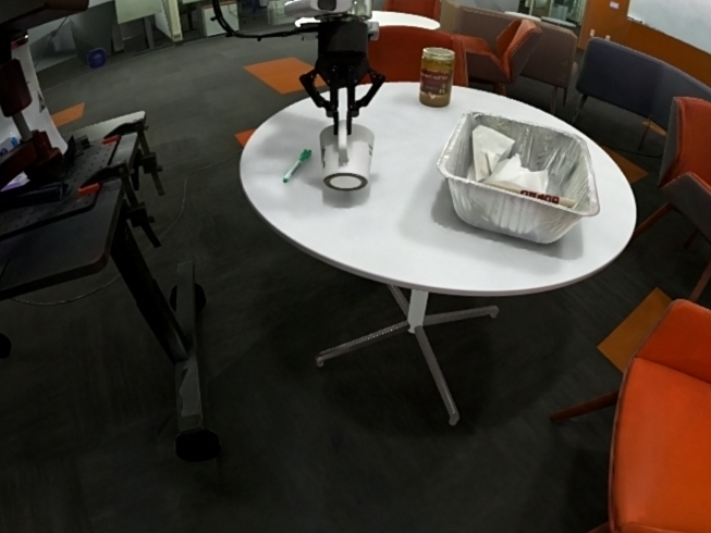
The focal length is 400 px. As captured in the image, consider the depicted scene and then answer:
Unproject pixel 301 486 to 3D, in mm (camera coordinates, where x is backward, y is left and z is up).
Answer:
(-1011, 158, -619)

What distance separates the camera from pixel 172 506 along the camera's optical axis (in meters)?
0.939

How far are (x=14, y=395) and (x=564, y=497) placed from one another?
6.545 ft

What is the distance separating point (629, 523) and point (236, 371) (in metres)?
1.200

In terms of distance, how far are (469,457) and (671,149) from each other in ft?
4.927

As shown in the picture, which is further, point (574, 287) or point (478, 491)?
point (574, 287)

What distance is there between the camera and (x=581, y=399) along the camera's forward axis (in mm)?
1177

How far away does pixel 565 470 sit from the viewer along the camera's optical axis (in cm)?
100.3

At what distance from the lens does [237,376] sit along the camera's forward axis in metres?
1.276

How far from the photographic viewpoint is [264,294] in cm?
154.8

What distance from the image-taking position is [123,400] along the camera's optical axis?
118.2 cm

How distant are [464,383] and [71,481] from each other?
1356 mm

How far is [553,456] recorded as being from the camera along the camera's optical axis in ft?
3.418

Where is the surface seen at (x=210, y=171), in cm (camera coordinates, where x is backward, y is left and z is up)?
(-226.3, 86.8, 57.1)

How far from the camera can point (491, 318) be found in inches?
57.22

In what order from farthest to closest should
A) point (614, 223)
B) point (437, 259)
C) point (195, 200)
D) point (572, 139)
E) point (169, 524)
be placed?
1. point (195, 200)
2. point (169, 524)
3. point (572, 139)
4. point (614, 223)
5. point (437, 259)

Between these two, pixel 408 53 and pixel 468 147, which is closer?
pixel 468 147
